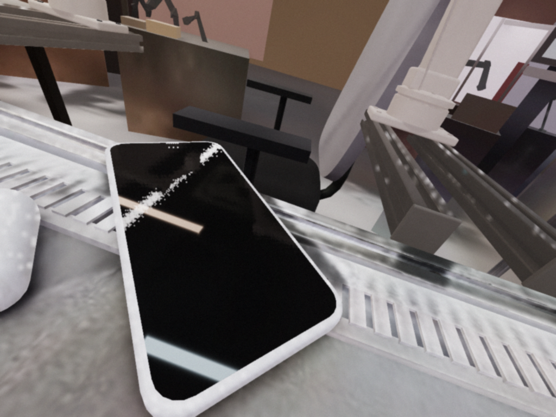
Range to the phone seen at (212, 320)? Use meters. around 0.078 meters
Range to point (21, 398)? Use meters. around 0.063 meters
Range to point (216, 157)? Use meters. around 0.162 meters
